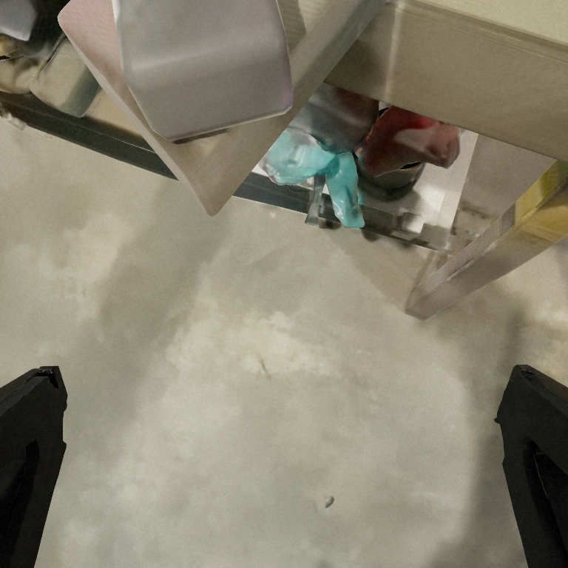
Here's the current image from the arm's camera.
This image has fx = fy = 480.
### Left or right: where is point 88,43 relative to the jaws?
Left

### Camera view: point 415,61 left or right of the gripper?
Right

### Distance, please: fingertips to point 339,55. Use metres.
0.269 metres

